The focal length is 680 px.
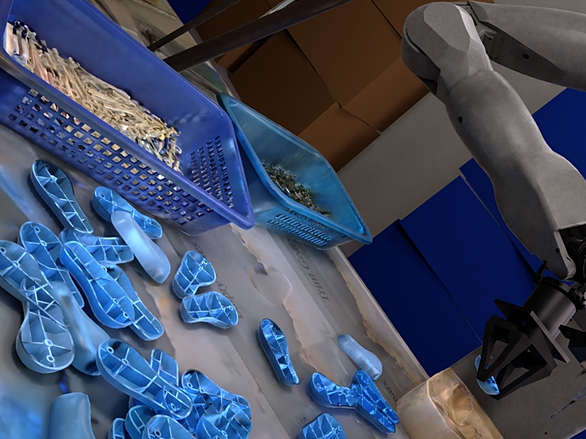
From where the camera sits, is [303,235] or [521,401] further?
[521,401]

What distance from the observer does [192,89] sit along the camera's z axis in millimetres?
782

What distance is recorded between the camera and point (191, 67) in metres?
0.87

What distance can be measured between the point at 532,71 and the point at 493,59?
0.07 meters

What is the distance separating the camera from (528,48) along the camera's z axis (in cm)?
105.4

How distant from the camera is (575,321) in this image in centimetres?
102.7

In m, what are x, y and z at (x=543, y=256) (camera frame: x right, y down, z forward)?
(0.339, 0.050, 0.917)

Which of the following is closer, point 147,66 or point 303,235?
point 147,66

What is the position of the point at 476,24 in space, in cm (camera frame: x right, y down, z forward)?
(29.4, -31.3, 108.7)

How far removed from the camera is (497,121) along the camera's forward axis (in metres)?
0.97

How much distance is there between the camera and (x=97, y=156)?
0.59 meters

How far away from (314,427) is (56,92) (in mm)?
364

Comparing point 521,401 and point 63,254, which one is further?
point 521,401

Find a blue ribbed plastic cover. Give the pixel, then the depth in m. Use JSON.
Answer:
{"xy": [86, 267], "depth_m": 0.501}

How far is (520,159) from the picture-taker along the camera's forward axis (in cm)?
94.2

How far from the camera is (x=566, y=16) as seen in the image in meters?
1.04

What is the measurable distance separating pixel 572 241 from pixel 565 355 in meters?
0.16

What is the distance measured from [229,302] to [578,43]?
71.5 centimetres
